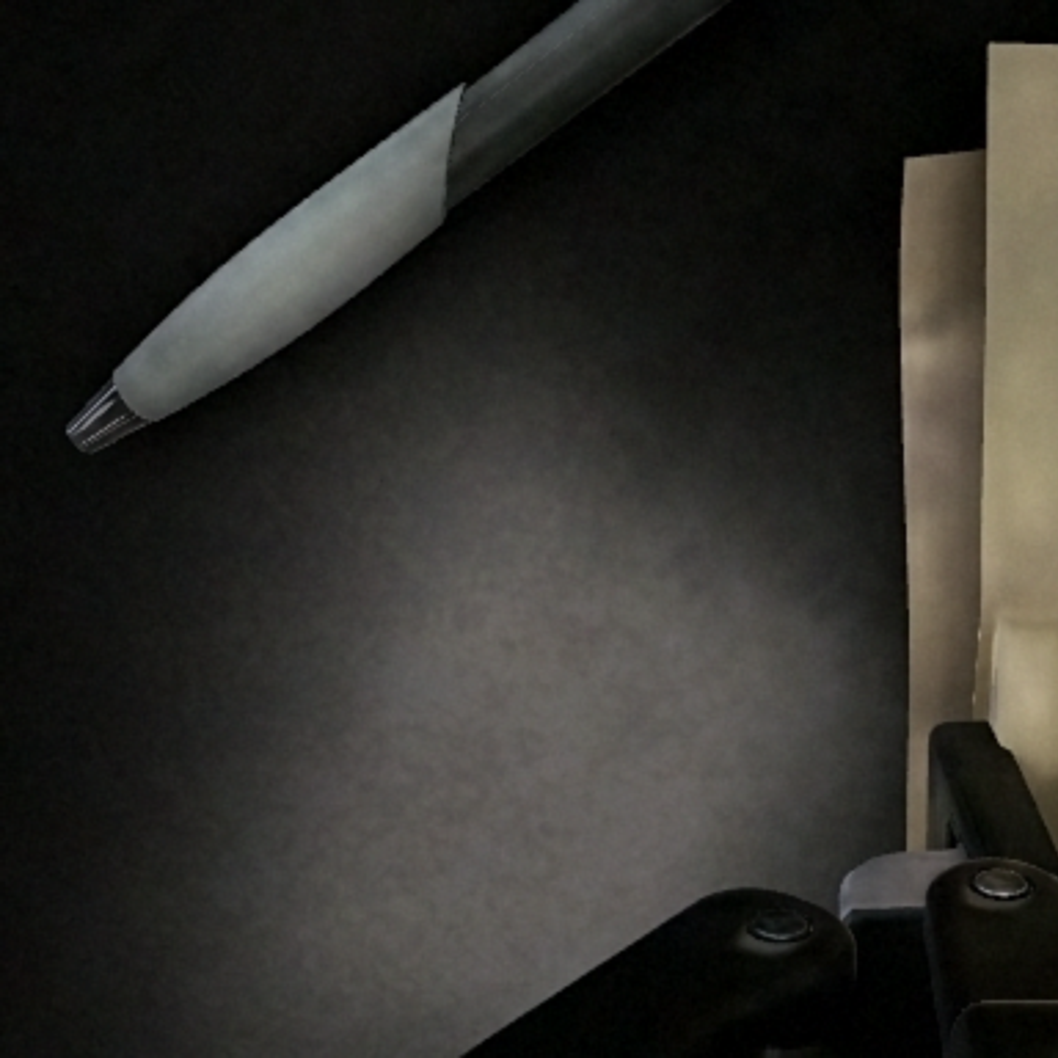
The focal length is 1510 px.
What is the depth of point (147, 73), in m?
0.161
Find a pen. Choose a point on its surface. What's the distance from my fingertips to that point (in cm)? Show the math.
Where the fingertips would meet: at (1025, 803), depth ≈ 16.7 cm
Pen: at (414, 158), depth ≈ 15.3 cm
Ahead = object depth − fingertip depth = 15.3 − 16.7 = -1.4 cm
Right of the fingertips ≈ -6.5 cm
Down from the fingertips ≈ -6.8 cm
Total distance = √(ahead² + right² + down²) = √((-1.4)² + (-6.5)² + (-6.8)²) = 9.5 cm
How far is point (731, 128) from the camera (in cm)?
16.1
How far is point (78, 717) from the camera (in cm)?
18.1
